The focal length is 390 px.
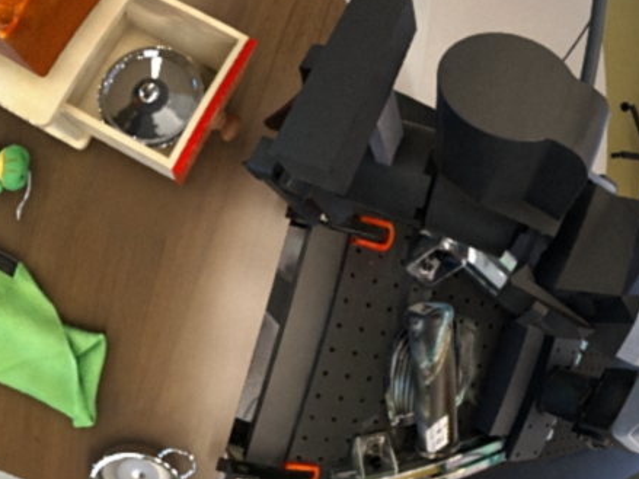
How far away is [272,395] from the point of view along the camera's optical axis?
371 mm

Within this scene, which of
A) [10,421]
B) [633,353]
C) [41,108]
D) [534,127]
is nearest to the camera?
[534,127]

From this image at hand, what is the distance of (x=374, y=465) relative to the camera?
0.37m

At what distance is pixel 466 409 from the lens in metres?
0.44

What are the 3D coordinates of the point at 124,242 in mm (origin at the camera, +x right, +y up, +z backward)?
(-175, -5, -324)

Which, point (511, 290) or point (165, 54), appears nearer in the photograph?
point (511, 290)

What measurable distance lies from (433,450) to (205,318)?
27.9 cm

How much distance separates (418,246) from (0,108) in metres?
0.44

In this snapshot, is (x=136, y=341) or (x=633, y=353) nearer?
(x=633, y=353)

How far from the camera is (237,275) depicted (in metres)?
0.36

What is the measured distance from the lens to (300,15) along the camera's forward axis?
36.5 cm

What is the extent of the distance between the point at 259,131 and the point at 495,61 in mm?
263

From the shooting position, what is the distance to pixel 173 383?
34.5 centimetres

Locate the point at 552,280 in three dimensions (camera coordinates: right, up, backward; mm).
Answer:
(110, -21, -163)

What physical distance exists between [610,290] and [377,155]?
0.13 metres

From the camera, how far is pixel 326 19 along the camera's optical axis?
37.5 cm

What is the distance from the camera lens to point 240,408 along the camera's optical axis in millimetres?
1086
